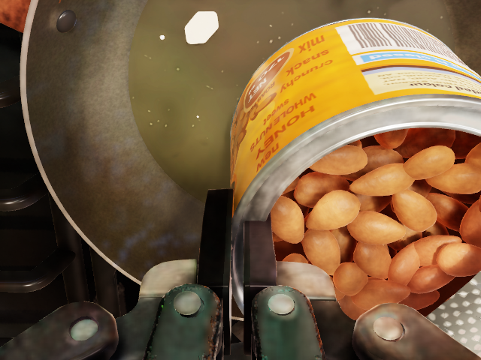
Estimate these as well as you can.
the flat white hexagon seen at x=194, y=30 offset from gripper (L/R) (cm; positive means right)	-2
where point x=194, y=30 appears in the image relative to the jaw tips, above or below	above
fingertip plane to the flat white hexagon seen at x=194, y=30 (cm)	9
